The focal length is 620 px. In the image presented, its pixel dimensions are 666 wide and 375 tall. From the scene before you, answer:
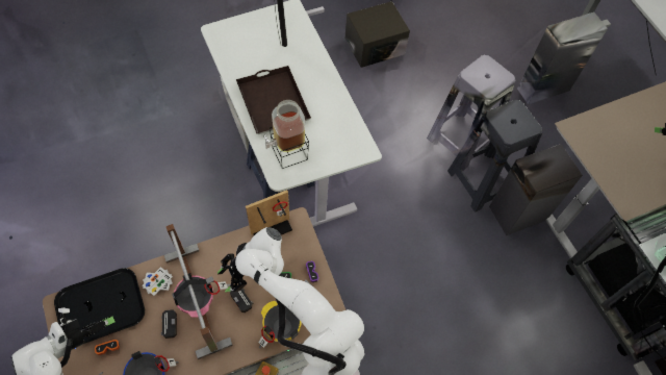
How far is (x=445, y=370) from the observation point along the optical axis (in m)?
3.413

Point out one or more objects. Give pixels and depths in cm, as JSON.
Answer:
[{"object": "rack", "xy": [201, 354], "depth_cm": 251.2}, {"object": "card", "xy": [153, 286], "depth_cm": 264.5}, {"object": "case", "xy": [171, 316], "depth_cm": 257.2}, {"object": "glass drink dispenser", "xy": [293, 127], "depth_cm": 269.5}]

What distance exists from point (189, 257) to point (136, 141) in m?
1.588

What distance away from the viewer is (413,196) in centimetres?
392.9

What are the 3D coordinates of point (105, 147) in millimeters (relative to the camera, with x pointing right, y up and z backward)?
(-1484, 261, -4013)

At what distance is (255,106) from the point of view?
10.225 ft

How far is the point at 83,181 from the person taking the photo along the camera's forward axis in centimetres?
388.7

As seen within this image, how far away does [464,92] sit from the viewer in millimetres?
3591

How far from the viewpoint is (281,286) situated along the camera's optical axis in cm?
206.3

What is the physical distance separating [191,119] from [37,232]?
46.80 inches

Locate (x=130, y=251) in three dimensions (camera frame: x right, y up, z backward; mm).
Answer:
(-1209, -382, -3675)

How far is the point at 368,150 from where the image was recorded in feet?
9.925

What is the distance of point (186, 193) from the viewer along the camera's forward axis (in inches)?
152.61

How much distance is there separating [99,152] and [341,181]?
158.5 centimetres

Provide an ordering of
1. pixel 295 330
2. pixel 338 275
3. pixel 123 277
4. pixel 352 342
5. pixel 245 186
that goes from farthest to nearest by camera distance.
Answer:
pixel 245 186, pixel 338 275, pixel 123 277, pixel 295 330, pixel 352 342

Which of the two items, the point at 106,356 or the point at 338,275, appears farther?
the point at 338,275

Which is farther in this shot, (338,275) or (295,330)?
(338,275)

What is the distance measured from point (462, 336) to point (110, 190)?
2320 millimetres
